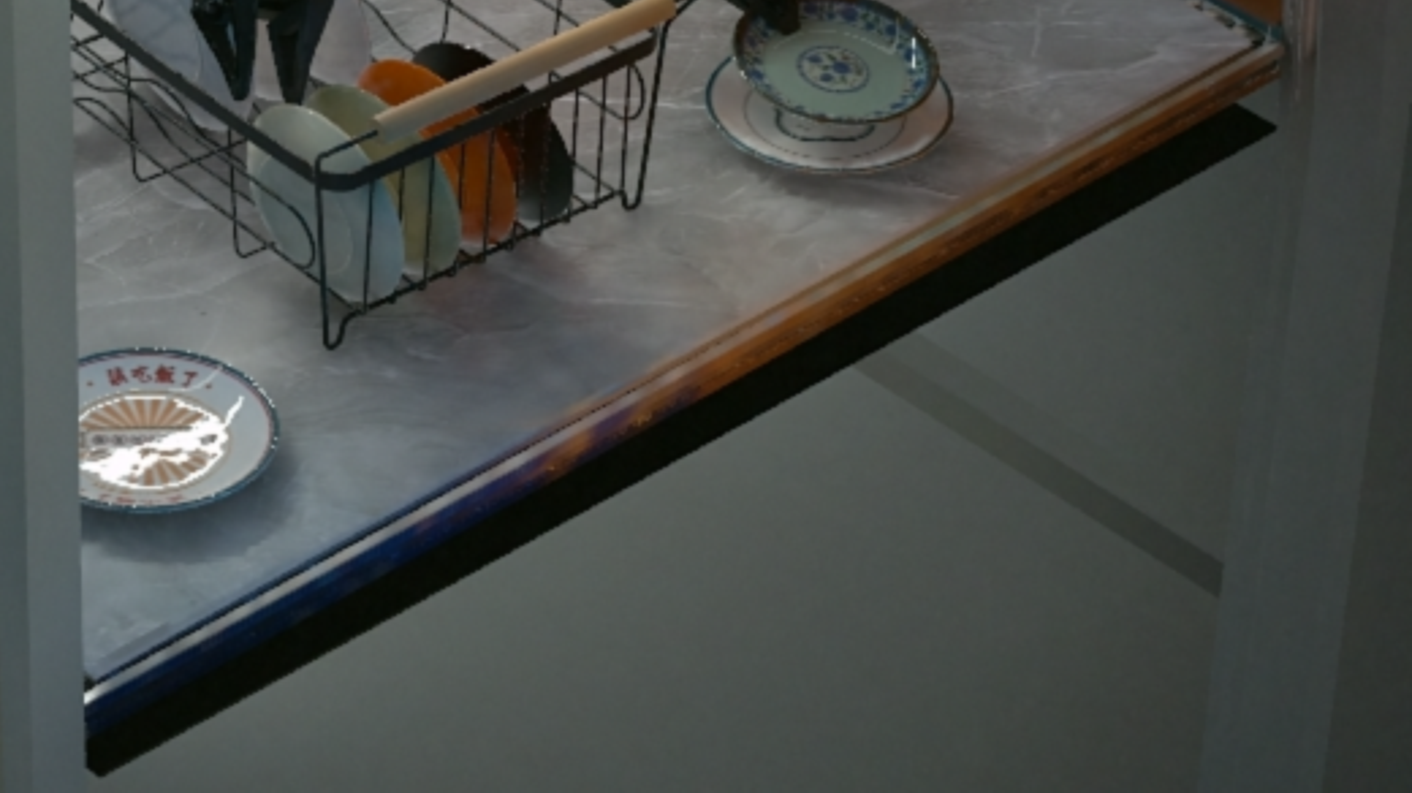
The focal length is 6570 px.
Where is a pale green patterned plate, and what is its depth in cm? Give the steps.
Position in the image: (832, 47)
Opposite edges: (733, 58), (936, 58)
Size in the image = 936 - 733 = 203 px
Real size ≈ 15.0 cm
Distance from the camera = focal length * real size / size in the image = 6570 * 15.0 / 203 = 485.5 cm
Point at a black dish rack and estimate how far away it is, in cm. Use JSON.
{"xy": [628, 17], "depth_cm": 450.0}
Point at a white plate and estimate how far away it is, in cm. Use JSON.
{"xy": [158, 438], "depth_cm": 441.8}
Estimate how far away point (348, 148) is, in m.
4.456
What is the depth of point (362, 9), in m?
4.671
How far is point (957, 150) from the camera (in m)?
4.733
